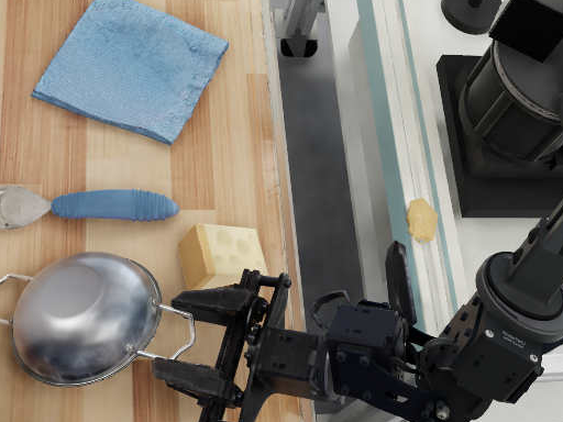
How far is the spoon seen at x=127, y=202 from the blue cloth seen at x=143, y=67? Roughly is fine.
12 cm
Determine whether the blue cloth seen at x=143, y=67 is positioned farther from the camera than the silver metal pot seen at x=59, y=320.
Yes
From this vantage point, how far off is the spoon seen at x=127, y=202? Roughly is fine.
54 cm
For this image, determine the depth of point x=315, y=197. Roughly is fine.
116 cm
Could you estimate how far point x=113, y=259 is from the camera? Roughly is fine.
49 cm
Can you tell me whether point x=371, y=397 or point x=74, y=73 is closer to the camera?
Point x=371, y=397
